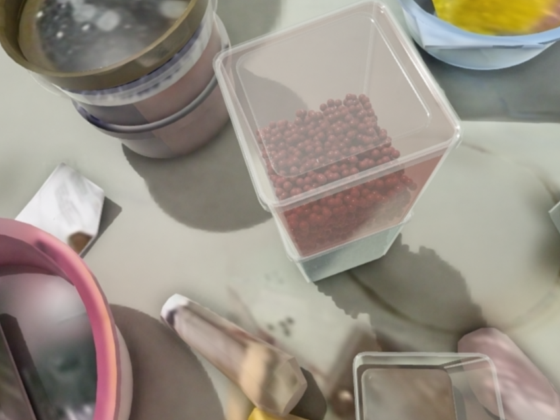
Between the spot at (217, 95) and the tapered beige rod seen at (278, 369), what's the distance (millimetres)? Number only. 145
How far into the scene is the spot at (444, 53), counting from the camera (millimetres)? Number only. 243
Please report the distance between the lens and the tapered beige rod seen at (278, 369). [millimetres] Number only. 187
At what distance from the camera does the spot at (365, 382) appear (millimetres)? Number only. 190
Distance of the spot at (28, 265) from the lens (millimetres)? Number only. 206
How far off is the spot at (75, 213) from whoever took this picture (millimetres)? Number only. 247
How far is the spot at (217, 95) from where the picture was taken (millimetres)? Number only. 231
